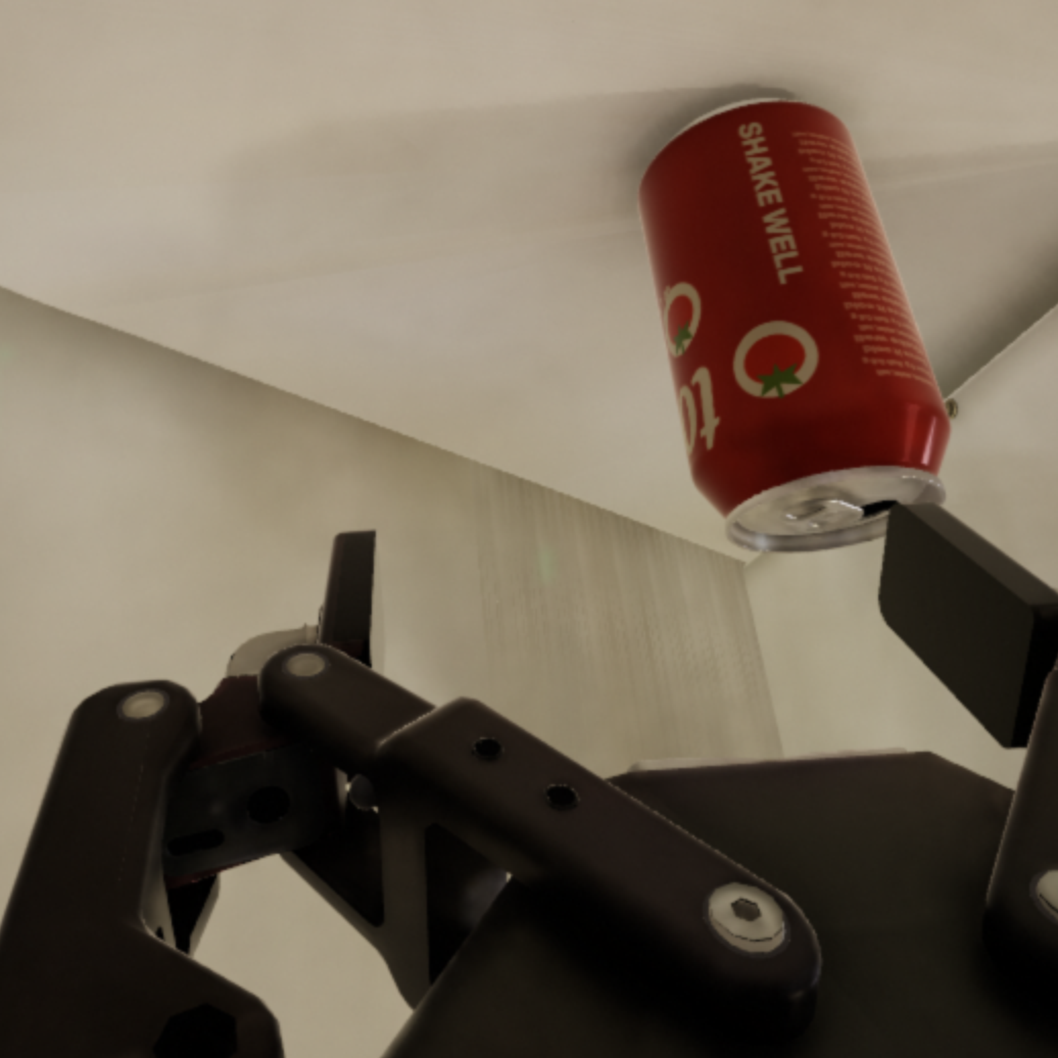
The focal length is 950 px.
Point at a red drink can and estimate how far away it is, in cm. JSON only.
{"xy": [795, 315], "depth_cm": 23.9}
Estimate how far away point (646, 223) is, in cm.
29.2
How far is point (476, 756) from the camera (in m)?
0.090
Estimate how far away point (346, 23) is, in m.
0.250
